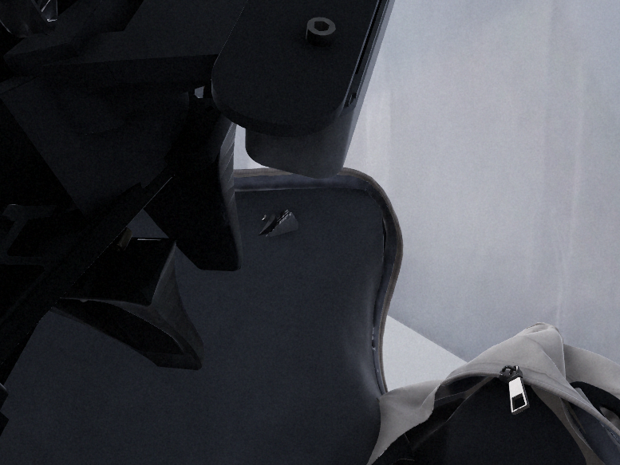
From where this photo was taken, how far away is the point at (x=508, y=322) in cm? 79.4
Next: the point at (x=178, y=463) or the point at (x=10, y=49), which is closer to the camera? point at (x=10, y=49)
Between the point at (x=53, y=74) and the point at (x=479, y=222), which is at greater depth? point at (x=479, y=222)
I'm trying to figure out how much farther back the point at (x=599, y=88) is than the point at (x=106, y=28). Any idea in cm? 49.3
